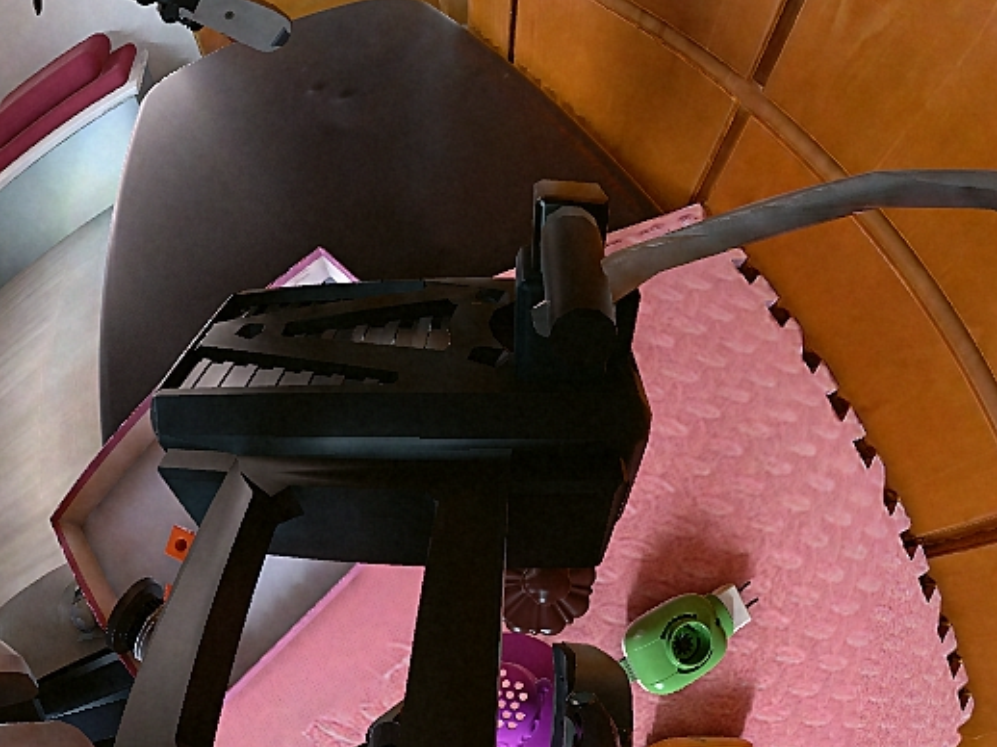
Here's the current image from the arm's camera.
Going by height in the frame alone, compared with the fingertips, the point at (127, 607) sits higher.
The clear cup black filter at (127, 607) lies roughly 0.227 m from the fingertips.
